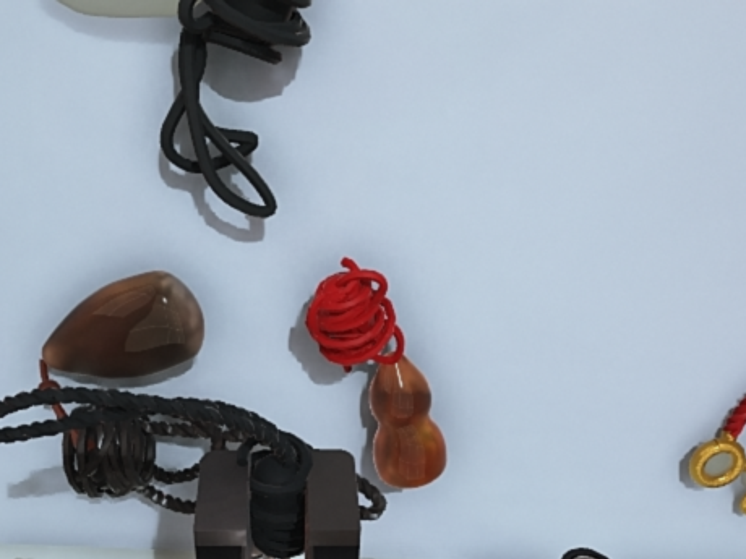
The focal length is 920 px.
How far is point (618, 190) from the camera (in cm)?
20.0
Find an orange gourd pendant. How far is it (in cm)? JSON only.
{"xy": [398, 435], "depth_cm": 21.1}
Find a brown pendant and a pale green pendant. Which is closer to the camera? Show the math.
Brown pendant: at (156, 302), depth ~ 18.9 cm
Pale green pendant: at (247, 38), depth ~ 16.5 cm
Depths: 16.5 < 18.9
Closer: pale green pendant
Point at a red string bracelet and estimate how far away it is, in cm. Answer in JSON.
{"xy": [712, 454], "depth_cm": 22.9}
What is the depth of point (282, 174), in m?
0.19
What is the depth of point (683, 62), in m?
0.19
